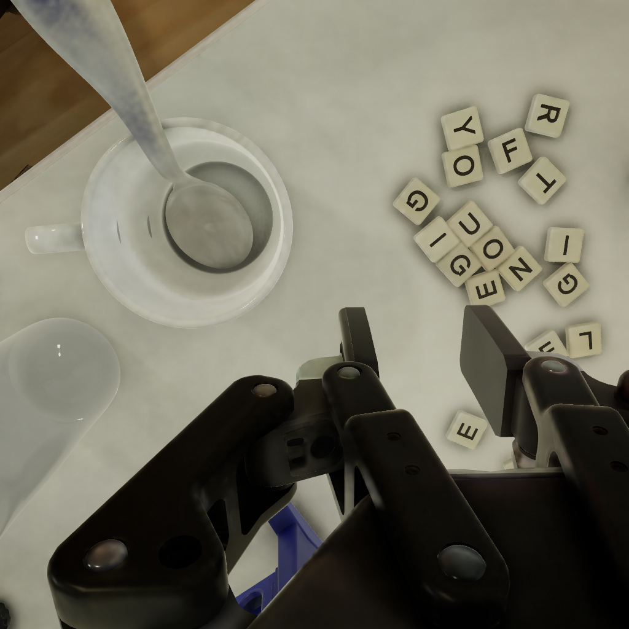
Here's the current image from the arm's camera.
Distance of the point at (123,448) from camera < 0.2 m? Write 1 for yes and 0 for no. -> 0
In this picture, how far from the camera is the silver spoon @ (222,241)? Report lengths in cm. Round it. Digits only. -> 31
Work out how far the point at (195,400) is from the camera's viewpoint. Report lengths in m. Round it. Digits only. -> 0.34
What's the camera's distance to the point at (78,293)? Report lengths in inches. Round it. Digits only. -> 13
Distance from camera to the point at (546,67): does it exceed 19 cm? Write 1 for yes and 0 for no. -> 1
